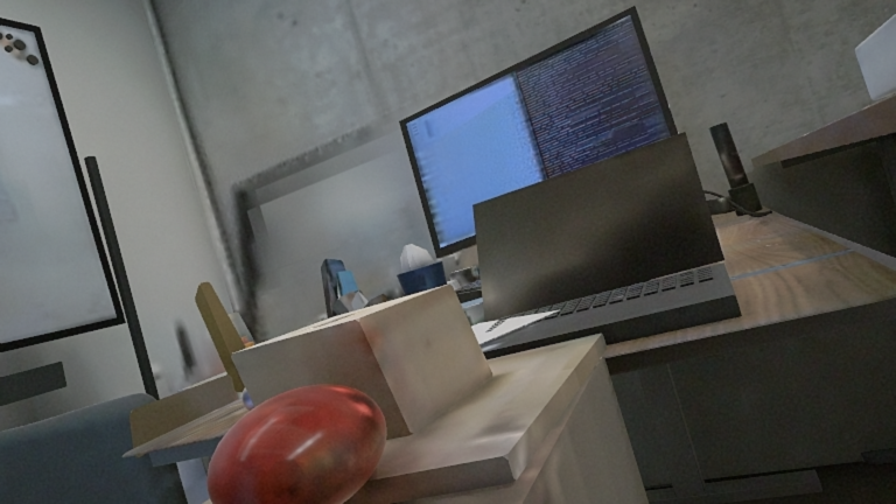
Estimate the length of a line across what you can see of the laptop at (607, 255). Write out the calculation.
True size ~ 26.5 cm
Edge pixels: (481, 295), (713, 223)
Apparent size = sqrt((713 - 481)**2 + (295 - 223)**2) = 243 px
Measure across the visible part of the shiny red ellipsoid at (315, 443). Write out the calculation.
True size ~ 7.1 cm
Edge pixels: (218, 443), (386, 443)
Apparent size = 386 - 218 = 168 px
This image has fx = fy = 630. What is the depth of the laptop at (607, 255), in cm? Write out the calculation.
Depth = focal length * true size / apparent size = 630 * 26.5 / 243 = 68.7 cm
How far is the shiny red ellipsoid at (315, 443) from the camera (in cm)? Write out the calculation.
Depth = focal length * true size / apparent size = 630 * 7.1 / 168 = 26.6 cm
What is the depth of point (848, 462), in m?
1.69
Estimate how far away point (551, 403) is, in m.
0.33
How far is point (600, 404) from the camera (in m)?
0.40
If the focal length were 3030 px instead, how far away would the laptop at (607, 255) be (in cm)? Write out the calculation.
Depth = focal length * true size / apparent size = 3030 * 26.5 / 243 = 330.4 cm
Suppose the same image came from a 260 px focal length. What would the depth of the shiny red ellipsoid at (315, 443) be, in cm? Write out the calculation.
Depth = focal length * true size / apparent size = 260 * 7.1 / 168 = 11.0 cm
